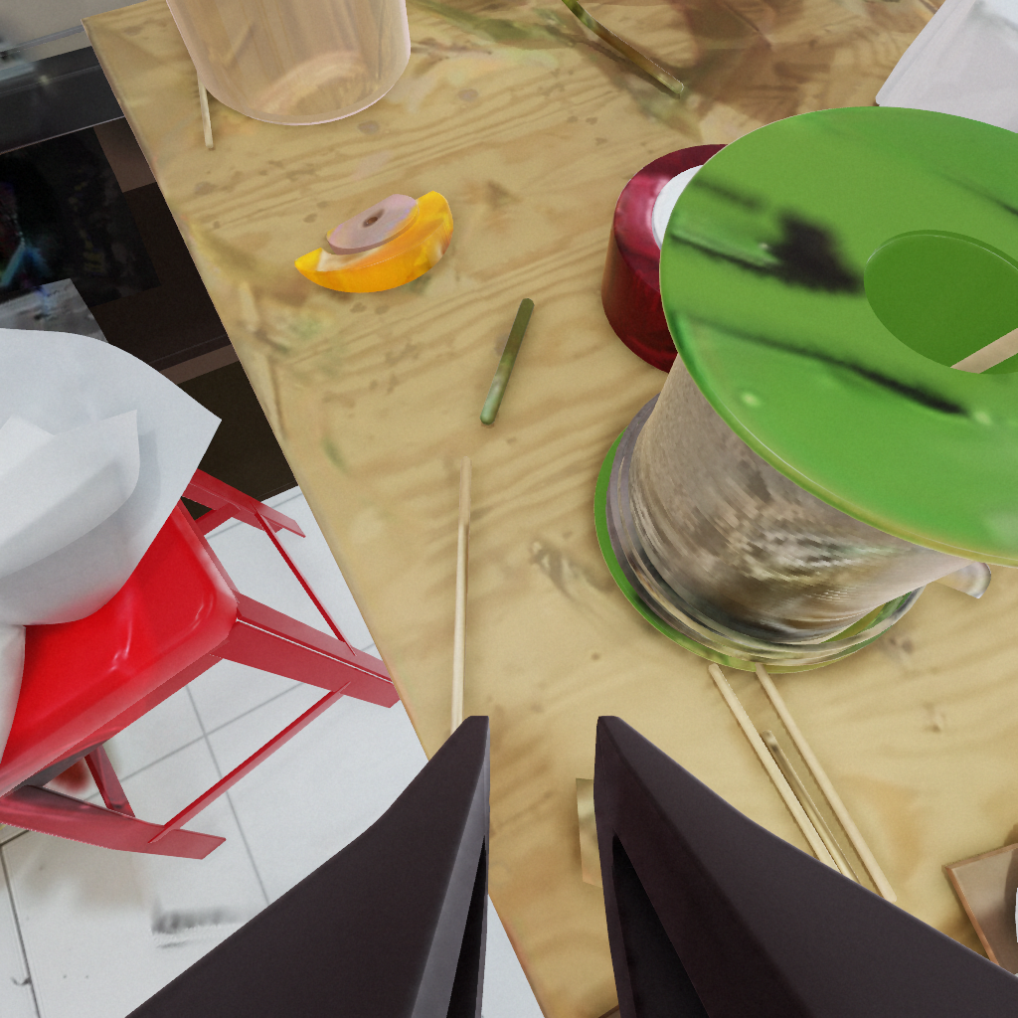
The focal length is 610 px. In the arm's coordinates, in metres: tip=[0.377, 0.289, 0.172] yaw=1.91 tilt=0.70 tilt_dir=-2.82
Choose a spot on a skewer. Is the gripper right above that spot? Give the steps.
Skewer: at (794, 809)
Spot straight below the gripper: (521, 760)
Gap right in the picture ≈ 0.073 m
Gap up in the picture ≈ -0.013 m
Picture right, in the arm's axes = (cos(yaw), sin(yaw)) = (cos(1.91), sin(1.91)) = (-0.333, 0.943)
Picture up, in the arm's axes = (-sin(yaw), cos(yaw)) = (-0.943, -0.333)
Move = gap right × picture right + gap up × picture up = 0.073 × (-0.333, 0.943) + (-0.013) × (-0.943, -0.333) = (-0.012, 0.073) m
Target = tip + move = (0.377, 0.289) + (-0.012, 0.073) = (0.365, 0.362) m
Distance to move = √((-0.012)² + 0.073²) = 0.074 m
Lined up (within 0.02 m)? 0.074 ≥ 0.02, so no
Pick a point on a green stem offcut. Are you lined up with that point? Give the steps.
Green stem offcut: at (494, 389)
Spot straight below the gripper: (521, 760)
Gap right in the picture ≈ -0.008 m
Gap up in the picture ≈ 0.119 m
Picture right, in the arm's axes = (cos(yaw), sin(yaw)) = (cos(1.91), sin(1.91)) = (-0.333, 0.943)
Picture up, in the arm's axes = (-sin(yaw), cos(yaw)) = (-0.943, -0.333)
Move = gap right × picture right + gap up × picture up = -0.008 × (-0.333, 0.943) + 0.119 × (-0.943, -0.333) = (-0.110, -0.047) m
Target = tip + move = (0.377, 0.289) + (-0.110, -0.047) = (0.267, 0.242) m
Distance to move = √((-0.110)² + (-0.047)²) = 0.120 m
Lined up (within 0.02 m)? 0.120 ≥ 0.02, so no
